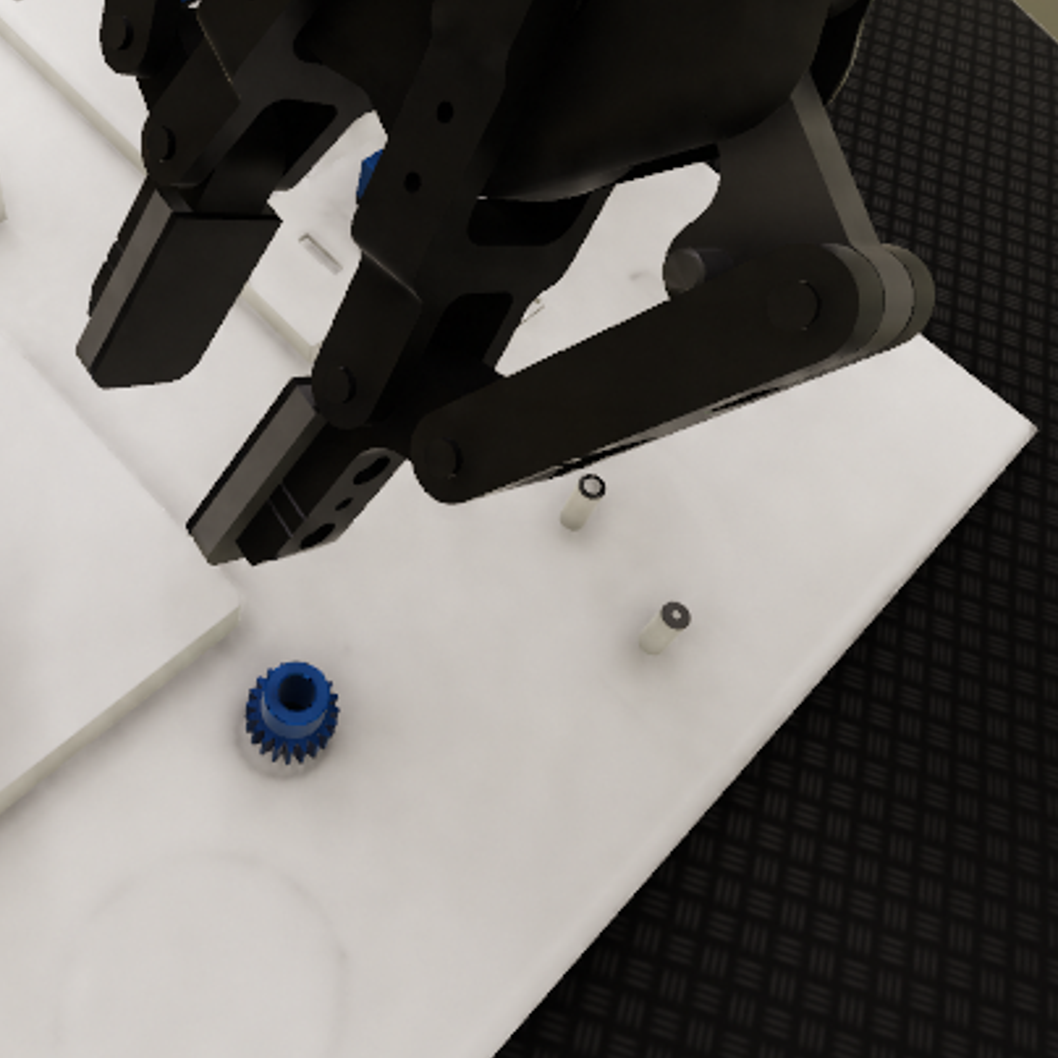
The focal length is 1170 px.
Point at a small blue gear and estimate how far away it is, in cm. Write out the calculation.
Pixel: (265, 708)
Edge pixels: (246, 703), (337, 721)
Size in the image = sqrt((337 - 246)**2 + (721 - 703)**2) = 93 px
Real size ~ 2.2 cm
Distance = focal length * real size / size in the image = 1170 * 2.2 / 93 = 27.7 cm
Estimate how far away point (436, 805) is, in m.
0.281
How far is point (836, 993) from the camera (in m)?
0.279
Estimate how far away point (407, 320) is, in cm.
14.7
